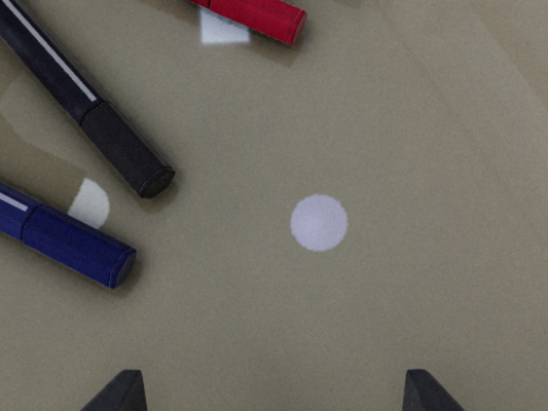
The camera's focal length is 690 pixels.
**Question:** Say the depth of the surface at (277, 217). Reply in plain English.
**Answer:** The depth at the surface at (277, 217) is 7.3 in.

**Question:** Give me the depth of the black marker cap near (136, 167). Reply in plain English.
**Answer:** Looking through the camera, the black marker cap near (136, 167) is about 6.9 in away.

**Question:** Please compute the straight-line distance between the blue marker cap near (84, 256) and the black marker cap near (136, 167). Reply in plain English.
**Answer:** distance from the blue marker cap near (84, 256) to the black marker cap near (136, 167) is roughly 1.0 in

**Question:** What's the range from the camera to the surface at (236, 102)? Reply in plain English.
**Answer:** The depth at the surface at (236, 102) is 7.7 in.

